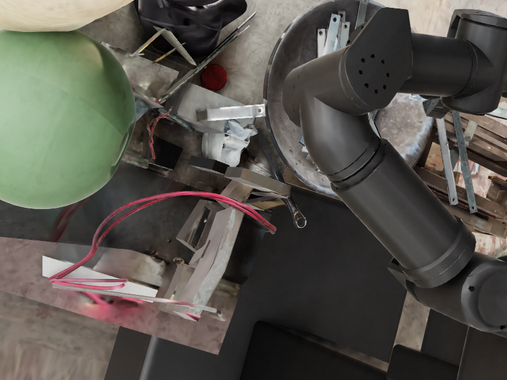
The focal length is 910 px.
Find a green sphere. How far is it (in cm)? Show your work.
Position in the image: (23, 112)
Edges: (45, 31), (45, 209)
Size in pixels = 209 - 31 = 178 px
Real size ≈ 23.5 cm
Depth = focal length · real size / size in pixels = 910 · 23.5 / 178 = 120.1 cm
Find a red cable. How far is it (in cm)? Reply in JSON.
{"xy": [59, 280], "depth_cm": 136.9}
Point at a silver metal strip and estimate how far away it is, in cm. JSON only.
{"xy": [471, 197], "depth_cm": 170.1}
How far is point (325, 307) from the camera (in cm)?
200.2
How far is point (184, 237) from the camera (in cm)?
144.4
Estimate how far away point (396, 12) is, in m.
1.01
